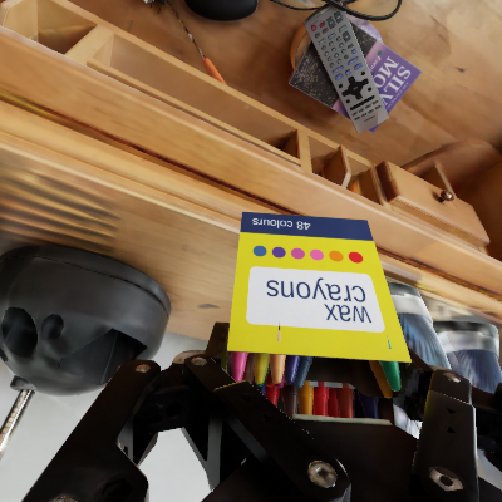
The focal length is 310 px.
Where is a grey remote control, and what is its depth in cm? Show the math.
Pixel: (362, 88)
Edge pixels: (319, 7), (377, 125)
Apparent size = sqrt((377 - 319)^2 + (125 - 7)^2) = 131 px
Real size: about 18.9 cm
Distance = focal length * real size / apparent size = 310 * 18.9 / 131 = 44.7 cm
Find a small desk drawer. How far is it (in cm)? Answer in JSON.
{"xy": [468, 230], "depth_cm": 48.7}
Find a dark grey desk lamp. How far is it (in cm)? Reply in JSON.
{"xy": [32, 300], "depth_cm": 23.1}
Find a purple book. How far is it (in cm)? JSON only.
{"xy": [385, 64], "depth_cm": 44.9}
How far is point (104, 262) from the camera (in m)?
0.261
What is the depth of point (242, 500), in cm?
6.4
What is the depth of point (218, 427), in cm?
8.6
